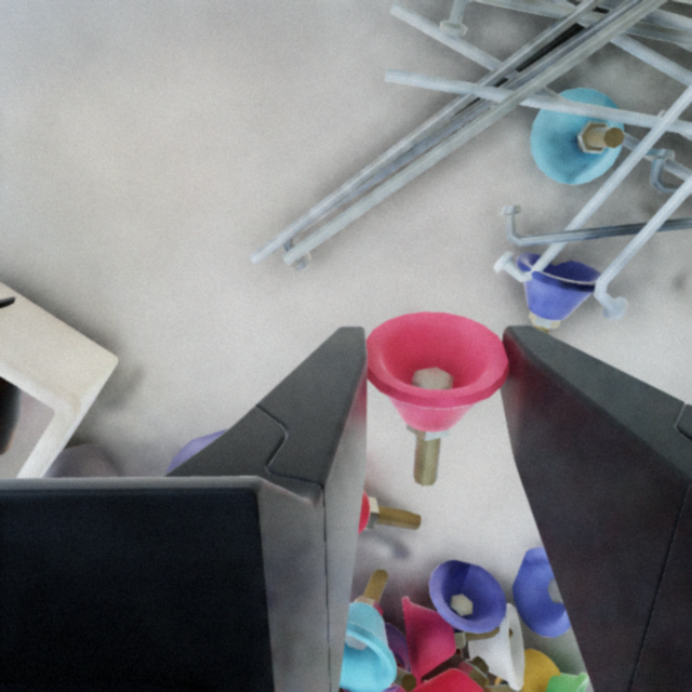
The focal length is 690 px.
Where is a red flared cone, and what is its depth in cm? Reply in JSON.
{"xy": [413, 359], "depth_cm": 11.5}
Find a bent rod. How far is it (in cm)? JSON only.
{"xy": [621, 304], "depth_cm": 14.8}
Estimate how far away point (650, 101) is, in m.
0.16
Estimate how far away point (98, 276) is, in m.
0.17
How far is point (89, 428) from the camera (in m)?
0.18
